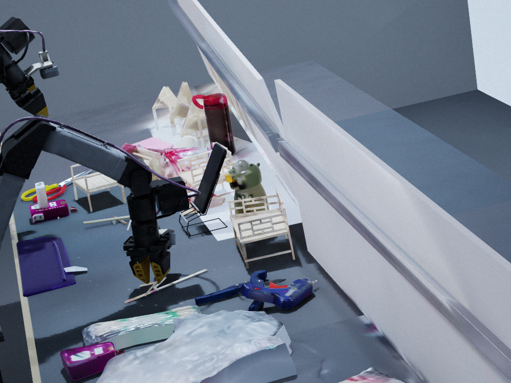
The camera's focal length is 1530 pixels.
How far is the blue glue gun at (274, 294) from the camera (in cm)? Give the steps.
Physical span ≈ 14.1 cm
Edges: (245, 296), (312, 292)
Span in pixels = √((312 - 245)² + (296 - 292)²) = 67 px
Distance from the camera = focal length × physical span / span in pixels = 1530 × 14.1 / 67 = 322.0 cm
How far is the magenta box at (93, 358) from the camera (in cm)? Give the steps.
Physical span ≈ 12.2 cm
Edges: (63, 366), (124, 351)
Span in pixels = √((124 - 63)² + (366 - 351)²) = 63 px
Distance from the camera = focal length × physical span / span in pixels = 1530 × 12.2 / 63 = 296.3 cm
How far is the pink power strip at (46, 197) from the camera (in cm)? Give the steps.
Physical span ≈ 9.9 cm
Edges: (43, 182), (51, 220)
Span in pixels = √((51 - 43)² + (220 - 182)²) = 39 px
Distance from the camera = focal length × physical span / span in pixels = 1530 × 9.9 / 39 = 388.4 cm
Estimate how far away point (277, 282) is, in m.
3.203
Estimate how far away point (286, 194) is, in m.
3.770
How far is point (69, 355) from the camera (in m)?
2.961
